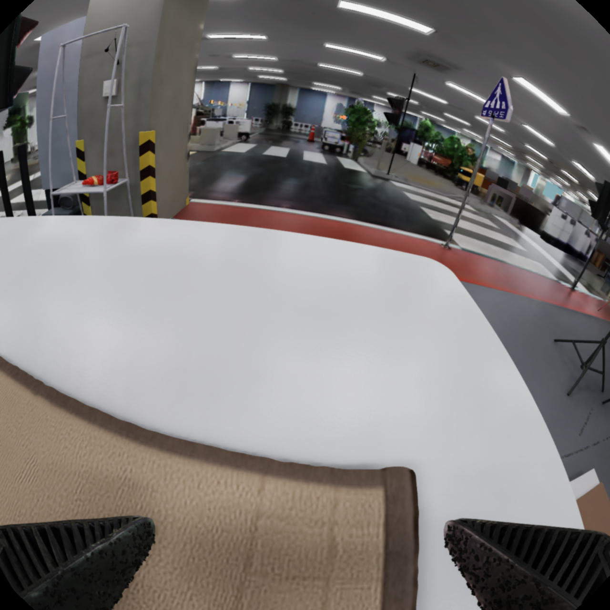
Operator: Is it the case that pixel column 392, row 306 is closer to the camera than the rack seen at column 105, row 186? Yes or no?
Robot: Yes.
Operator: Distance from camera to pixel column 173, row 351 minus distance to pixel column 463, row 506: what is it?
Robot: By about 0.059 metres.
Operator: How far from the camera would you say pixel column 187, row 337 is?
Robot: It's 0.191 metres away.
Operator: Would you say pixel column 151, row 422 lies more than 0.078 metres from where the camera is? Yes or no?
Robot: Yes.
Operator: How much distance separates the camera from pixel column 289, row 374?
Robot: Roughly 0.184 metres.
Operator: 0.3 metres: is pixel column 331, row 468 farther than that from the camera? Yes or no?
Robot: No.
